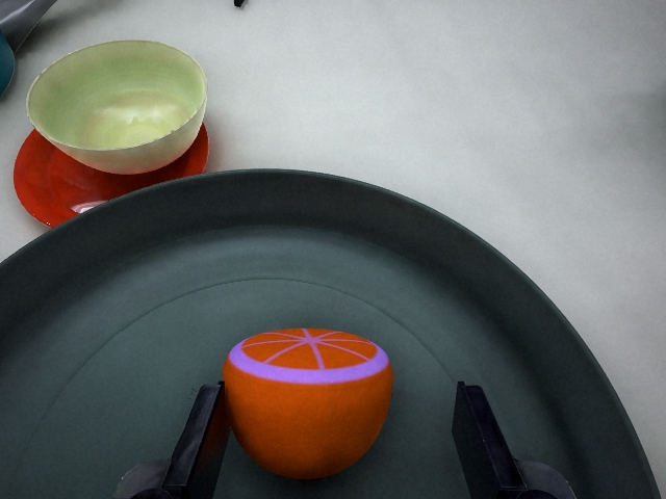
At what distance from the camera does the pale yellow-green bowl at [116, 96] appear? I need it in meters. approx. 0.243 meters
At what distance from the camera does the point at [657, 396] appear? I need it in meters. approx. 0.184 meters
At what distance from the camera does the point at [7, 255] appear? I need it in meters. approx. 0.209 meters
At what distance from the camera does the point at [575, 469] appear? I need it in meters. approx. 0.157 meters
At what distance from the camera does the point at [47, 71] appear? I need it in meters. approx. 0.215 meters
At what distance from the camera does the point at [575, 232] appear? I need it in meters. approx. 0.223 meters
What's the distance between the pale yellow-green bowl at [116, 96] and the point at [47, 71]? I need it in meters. approx. 0.034 meters
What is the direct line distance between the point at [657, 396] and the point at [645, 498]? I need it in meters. approx. 0.066 meters
